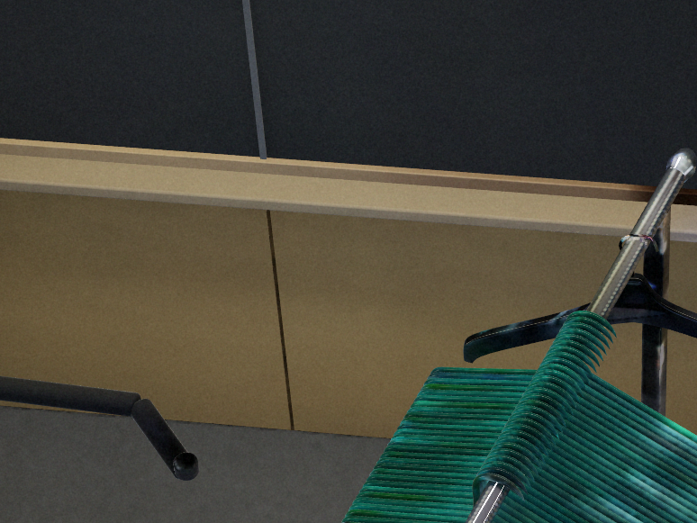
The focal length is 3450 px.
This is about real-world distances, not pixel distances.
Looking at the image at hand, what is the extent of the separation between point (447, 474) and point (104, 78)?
1492 mm

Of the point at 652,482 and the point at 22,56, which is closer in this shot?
the point at 652,482

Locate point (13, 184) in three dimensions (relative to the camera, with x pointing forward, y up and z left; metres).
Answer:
(5.373, 0.121, 0.521)

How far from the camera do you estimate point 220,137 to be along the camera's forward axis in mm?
5316

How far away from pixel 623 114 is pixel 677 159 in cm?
110.5

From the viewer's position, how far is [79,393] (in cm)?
417.0

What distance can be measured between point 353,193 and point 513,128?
0.928ft

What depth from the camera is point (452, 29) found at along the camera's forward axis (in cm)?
505.7

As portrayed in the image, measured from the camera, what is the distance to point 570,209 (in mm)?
5265

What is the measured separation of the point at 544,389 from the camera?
382.3 cm

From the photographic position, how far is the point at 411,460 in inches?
157.01

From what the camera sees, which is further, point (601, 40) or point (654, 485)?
point (601, 40)

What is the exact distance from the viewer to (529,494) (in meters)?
3.87

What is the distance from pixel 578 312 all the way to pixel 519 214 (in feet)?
4.50

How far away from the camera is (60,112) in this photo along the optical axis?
17.477 ft

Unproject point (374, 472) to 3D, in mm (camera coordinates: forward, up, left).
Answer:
(4004, -245, -30)

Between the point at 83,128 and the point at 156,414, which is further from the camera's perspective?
the point at 83,128

